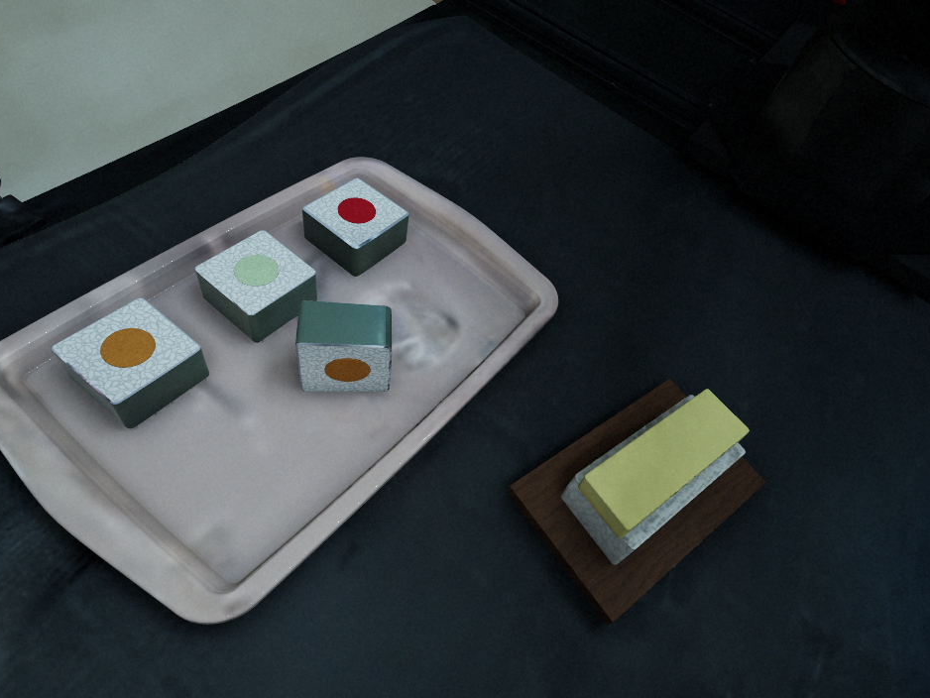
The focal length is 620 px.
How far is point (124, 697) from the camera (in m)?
0.199
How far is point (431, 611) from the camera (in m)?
0.235
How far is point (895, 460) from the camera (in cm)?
33.1
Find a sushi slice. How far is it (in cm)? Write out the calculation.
Location: (125, 380)
Edges: (104, 316), (165, 405)
Span in the image = √((165 − 104)² + (405 − 316)²) = 108 px
True span ≈ 4.2 cm
Depth = focal length × true span / span in the image = 620 × 4.2 / 108 = 24.1 cm
